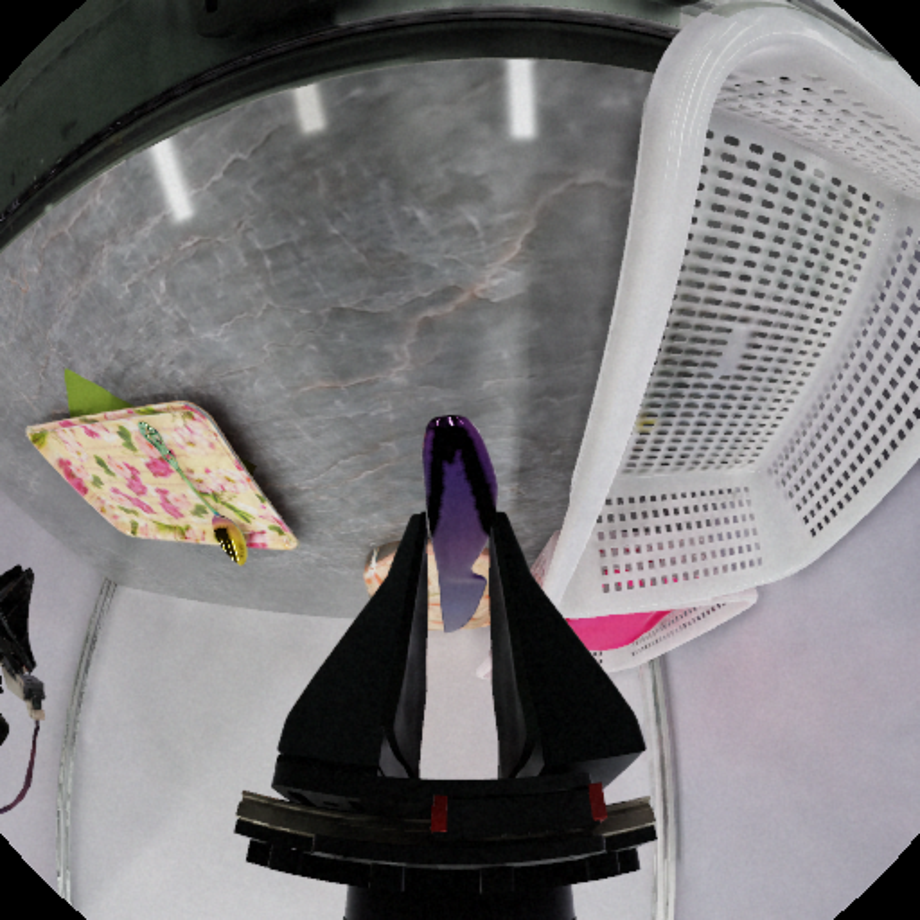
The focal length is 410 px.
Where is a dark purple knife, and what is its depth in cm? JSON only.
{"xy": [446, 442], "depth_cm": 8.8}
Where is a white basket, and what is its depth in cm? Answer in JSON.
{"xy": [579, 581], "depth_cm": 29.2}
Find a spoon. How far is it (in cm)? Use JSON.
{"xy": [234, 534], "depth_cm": 39.5}
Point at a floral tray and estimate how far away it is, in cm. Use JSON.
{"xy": [137, 509], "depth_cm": 38.4}
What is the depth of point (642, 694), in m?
0.540
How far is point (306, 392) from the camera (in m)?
0.261
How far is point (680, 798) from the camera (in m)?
0.395
